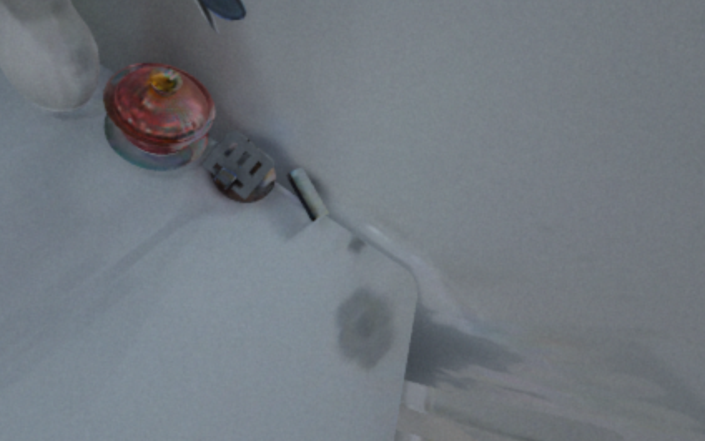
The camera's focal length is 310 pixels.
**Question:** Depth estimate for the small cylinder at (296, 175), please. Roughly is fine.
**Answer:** 0.46 meters

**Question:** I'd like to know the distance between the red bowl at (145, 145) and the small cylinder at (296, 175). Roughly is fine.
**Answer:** 0.22 meters

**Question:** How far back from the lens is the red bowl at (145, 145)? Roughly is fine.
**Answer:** 0.30 meters

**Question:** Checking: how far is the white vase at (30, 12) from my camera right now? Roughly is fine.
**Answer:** 0.19 meters

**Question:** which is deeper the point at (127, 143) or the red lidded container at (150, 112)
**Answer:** the point at (127, 143)

